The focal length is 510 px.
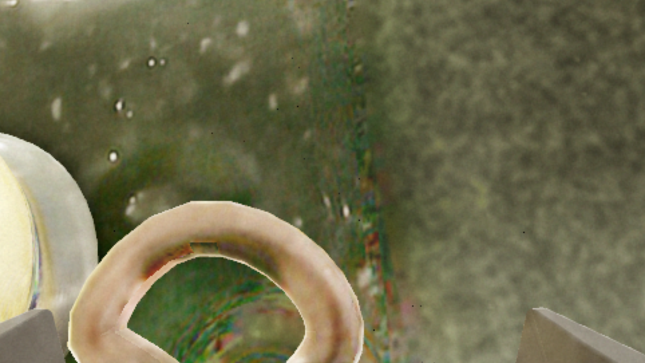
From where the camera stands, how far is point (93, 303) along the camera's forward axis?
0.136 metres

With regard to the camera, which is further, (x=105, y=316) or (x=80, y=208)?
(x=80, y=208)

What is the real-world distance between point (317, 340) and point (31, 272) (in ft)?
0.352

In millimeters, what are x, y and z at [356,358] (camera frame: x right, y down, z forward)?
(9, 46, 132)

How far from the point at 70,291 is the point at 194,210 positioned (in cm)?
9.3

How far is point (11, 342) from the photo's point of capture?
0.071 m

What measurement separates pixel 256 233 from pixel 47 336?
0.204ft

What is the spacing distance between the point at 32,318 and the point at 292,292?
6.9 cm

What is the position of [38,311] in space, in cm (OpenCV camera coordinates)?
(-4.5, 2.1, 7.9)

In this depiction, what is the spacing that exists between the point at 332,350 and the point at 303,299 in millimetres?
15

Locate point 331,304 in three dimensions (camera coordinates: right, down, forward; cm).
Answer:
(0.2, 3.2, 13.1)

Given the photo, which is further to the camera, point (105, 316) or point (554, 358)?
point (105, 316)

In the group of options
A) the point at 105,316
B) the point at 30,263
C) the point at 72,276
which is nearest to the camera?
the point at 105,316

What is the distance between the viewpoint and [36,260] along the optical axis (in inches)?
7.05

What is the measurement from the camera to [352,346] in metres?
0.130

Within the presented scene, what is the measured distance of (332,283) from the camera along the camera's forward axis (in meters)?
0.133

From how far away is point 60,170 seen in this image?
0.214 metres

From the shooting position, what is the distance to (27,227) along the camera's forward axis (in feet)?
0.562

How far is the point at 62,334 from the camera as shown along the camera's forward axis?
19.7 centimetres

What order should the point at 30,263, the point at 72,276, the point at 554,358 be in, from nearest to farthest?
the point at 554,358 → the point at 30,263 → the point at 72,276

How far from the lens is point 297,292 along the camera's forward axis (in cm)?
13.3
